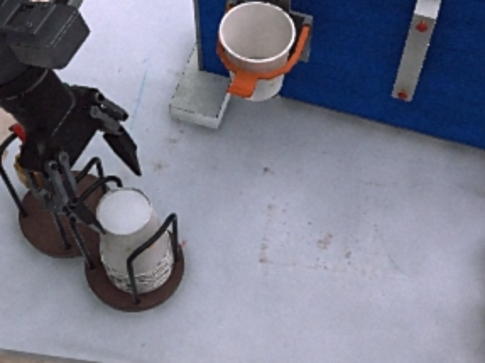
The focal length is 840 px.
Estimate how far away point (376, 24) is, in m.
0.876
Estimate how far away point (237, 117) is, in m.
1.033
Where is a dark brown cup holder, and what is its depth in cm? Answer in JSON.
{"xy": [43, 232], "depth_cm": 93.0}
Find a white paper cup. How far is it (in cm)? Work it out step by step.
Location: (267, 34)
Edges: (219, 37), (293, 37)
Size in pixels = 293 − 219 = 74 px
True size ≈ 7.2 cm
Depth = focal length × true size ÷ size in pixels = 840 × 7.2 ÷ 74 = 81.7 cm
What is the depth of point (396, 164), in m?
1.019
